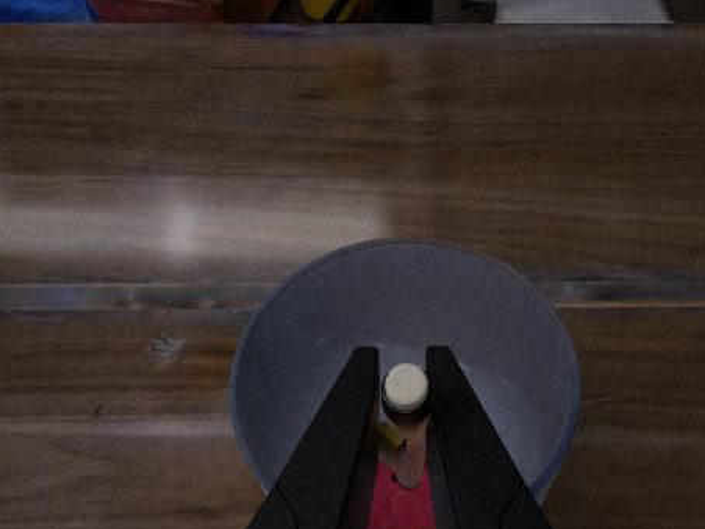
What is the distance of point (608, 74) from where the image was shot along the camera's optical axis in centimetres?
51.3

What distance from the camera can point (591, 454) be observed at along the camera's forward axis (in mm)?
337

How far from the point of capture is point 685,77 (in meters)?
0.505

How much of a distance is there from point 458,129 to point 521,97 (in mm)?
55

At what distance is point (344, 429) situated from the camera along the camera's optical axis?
4.36 inches

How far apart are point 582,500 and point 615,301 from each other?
116 mm

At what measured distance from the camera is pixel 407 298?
22.4cm

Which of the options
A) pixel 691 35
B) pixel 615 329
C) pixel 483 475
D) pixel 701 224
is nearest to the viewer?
pixel 483 475

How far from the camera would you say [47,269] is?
435 mm

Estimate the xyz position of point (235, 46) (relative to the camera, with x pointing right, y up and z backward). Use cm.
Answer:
(-8.8, 16.5, -56.2)

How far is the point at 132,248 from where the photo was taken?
44.1 centimetres

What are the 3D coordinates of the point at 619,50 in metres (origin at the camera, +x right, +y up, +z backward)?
(0.198, 0.158, -0.529)

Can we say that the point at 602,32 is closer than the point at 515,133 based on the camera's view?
No

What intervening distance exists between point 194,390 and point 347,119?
8.57 inches

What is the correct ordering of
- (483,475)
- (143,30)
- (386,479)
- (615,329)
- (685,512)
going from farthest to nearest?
(143,30), (615,329), (685,512), (386,479), (483,475)

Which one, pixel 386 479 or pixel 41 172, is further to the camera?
pixel 41 172

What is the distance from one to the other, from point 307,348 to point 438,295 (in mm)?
43

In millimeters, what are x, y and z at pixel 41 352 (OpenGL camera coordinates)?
(-163, -47, -399)

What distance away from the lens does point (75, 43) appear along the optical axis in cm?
57.7

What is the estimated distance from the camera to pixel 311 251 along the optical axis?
42.9 centimetres

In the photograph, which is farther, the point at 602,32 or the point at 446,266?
the point at 602,32

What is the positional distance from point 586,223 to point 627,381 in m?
0.107

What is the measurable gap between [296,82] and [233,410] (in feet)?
1.283
